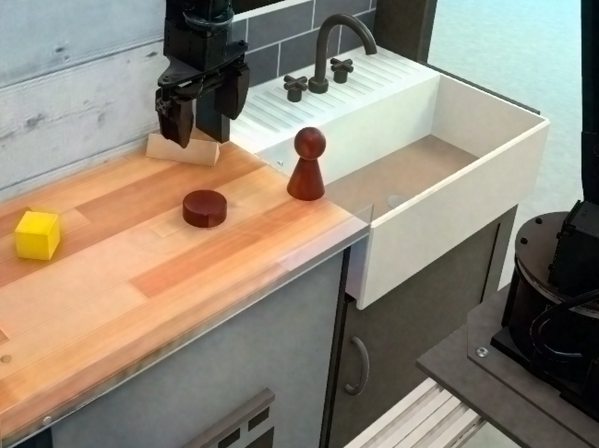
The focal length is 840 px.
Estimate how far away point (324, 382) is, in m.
0.897
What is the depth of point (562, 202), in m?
1.833
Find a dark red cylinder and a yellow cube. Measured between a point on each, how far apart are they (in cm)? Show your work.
Dark red cylinder: at (199, 211), depth ≈ 77.2 cm
Yellow cube: at (29, 236), depth ≈ 71.1 cm
Offset across the image ≈ 14.0 cm
Depth offset = 77.2 - 71.1 = 6.1 cm
Straight-line distance = √(offset across the image² + depth offset²) = √(14.0² + 6.1²) = 15.3 cm
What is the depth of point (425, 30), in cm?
167.2
